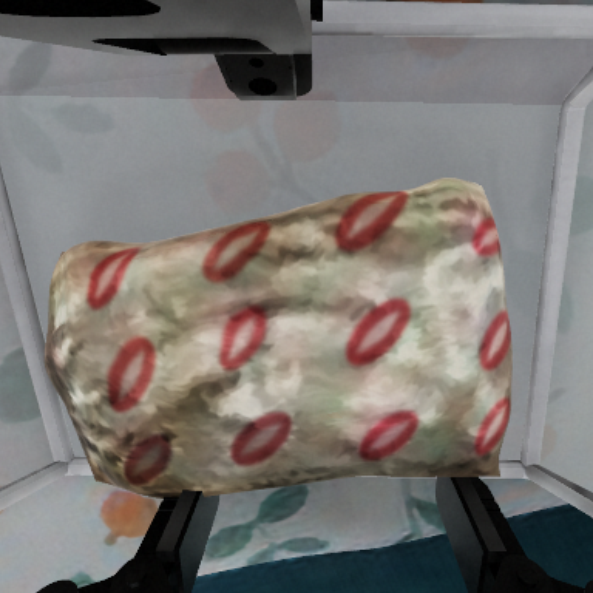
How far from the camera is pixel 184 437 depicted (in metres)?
0.115

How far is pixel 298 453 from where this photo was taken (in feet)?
0.377

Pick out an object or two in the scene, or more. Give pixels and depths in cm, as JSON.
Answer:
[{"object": "pale gold package", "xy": [237, 368], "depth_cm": 10.7}]

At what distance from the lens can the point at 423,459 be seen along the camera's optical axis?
116 mm

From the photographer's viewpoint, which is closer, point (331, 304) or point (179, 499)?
point (331, 304)

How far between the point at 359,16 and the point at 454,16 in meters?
0.022

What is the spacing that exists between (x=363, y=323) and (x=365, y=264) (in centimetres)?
1.7

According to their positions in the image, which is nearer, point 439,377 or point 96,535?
point 439,377

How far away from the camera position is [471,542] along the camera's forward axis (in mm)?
108

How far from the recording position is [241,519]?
16.7 cm

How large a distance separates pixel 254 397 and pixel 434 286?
62mm

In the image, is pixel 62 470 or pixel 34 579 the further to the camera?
pixel 34 579

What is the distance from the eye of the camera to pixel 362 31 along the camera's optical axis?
7.9cm

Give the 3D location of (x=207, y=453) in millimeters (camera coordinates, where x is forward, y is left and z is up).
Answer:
(117, 27, -49)

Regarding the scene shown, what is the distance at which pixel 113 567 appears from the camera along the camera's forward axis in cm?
18.0

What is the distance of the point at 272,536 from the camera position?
0.169 meters

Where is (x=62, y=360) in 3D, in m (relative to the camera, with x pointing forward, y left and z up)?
(0.117, 0.072, -0.019)

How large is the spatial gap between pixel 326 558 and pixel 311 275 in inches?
5.80
